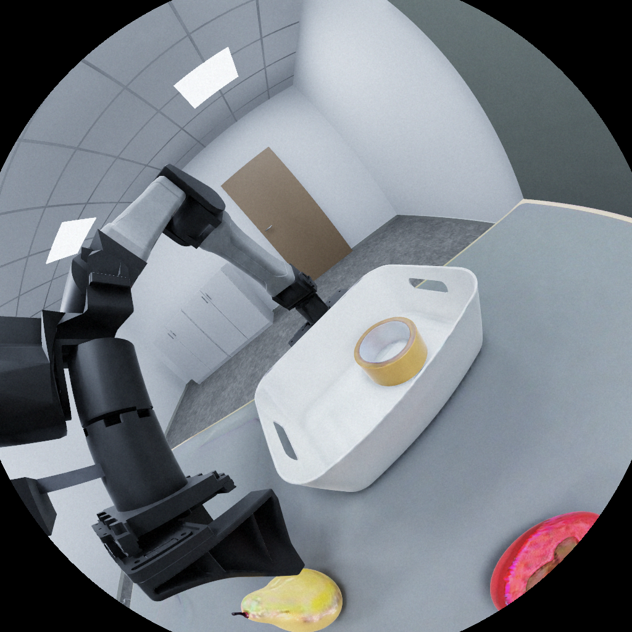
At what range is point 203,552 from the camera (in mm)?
60

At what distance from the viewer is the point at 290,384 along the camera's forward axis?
13.88 inches

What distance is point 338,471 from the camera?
6.47 inches

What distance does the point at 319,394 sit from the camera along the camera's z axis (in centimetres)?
36.6

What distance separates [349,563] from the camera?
14.2 cm

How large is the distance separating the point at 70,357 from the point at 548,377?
39.4 centimetres

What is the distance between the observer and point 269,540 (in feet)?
0.342

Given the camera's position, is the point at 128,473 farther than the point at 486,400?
No

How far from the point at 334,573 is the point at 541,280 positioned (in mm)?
432

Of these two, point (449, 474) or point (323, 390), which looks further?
point (323, 390)

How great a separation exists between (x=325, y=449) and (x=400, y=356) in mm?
156

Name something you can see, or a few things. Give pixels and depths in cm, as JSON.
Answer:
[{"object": "yellow tape", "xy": [399, 366], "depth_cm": 27.0}, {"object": "white container", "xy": [310, 395], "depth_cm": 36.2}]

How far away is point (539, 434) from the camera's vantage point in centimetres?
12.6

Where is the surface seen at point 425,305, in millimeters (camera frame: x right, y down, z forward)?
(164, -15, 333)

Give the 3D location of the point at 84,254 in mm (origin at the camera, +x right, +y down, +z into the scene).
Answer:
(-168, -45, 111)

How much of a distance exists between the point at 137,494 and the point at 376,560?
0.678ft

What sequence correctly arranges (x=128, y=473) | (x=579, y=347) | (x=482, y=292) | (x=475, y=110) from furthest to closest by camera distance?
(x=475, y=110) > (x=482, y=292) > (x=579, y=347) > (x=128, y=473)

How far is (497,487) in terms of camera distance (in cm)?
12.2
